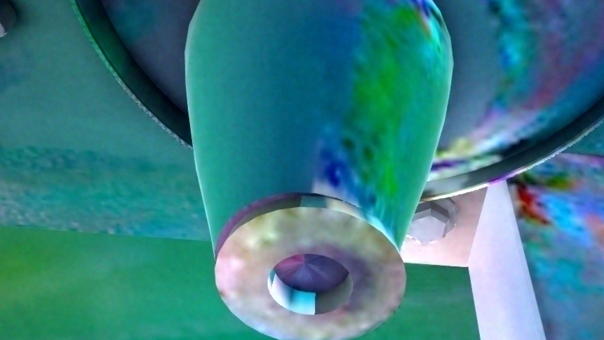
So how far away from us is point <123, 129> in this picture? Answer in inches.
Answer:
~8.6 inches
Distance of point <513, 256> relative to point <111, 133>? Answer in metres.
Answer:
~0.114 metres
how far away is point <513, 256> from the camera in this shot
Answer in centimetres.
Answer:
~19.1 centimetres
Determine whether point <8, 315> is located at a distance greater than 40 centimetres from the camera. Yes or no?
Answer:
no
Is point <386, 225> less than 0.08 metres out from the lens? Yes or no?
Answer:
no
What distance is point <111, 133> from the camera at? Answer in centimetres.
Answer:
~22.0 centimetres
